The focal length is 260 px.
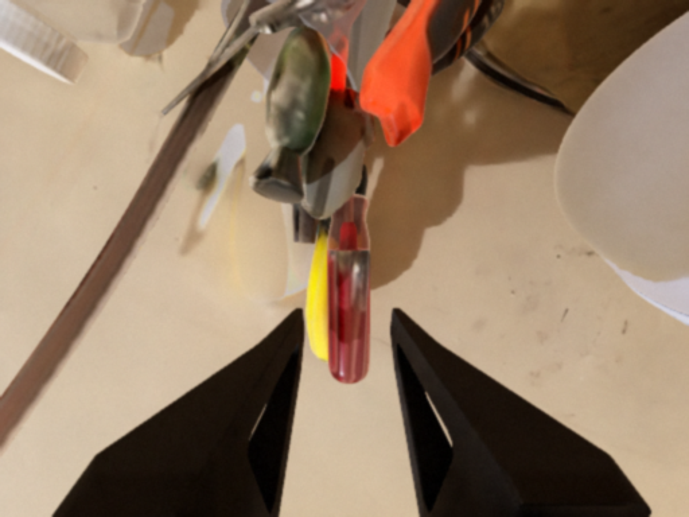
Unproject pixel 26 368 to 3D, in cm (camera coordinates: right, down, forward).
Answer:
(-8.9, 3.1, 7.3)

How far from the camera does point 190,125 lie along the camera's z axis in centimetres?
8.4

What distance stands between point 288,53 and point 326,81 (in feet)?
0.045

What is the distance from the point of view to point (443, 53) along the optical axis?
3.93 inches

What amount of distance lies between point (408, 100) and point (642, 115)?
0.087 metres

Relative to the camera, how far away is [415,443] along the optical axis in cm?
8.4

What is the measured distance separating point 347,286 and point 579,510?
0.085 meters

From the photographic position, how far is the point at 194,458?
0.041m

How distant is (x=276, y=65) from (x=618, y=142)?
5.14 inches

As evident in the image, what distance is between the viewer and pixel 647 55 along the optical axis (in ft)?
0.343

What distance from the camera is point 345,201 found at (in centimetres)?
10.9

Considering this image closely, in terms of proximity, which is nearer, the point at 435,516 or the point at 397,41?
the point at 435,516

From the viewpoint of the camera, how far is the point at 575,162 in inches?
4.70

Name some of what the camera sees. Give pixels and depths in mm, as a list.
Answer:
- red handled screwdriver (355, 318): 115 mm
- metal tweezers (276, 18): 82 mm

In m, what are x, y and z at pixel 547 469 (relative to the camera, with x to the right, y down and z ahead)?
(0.030, 0.031, 0.039)

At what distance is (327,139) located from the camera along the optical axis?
101 millimetres

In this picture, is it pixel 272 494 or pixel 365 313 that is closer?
pixel 272 494
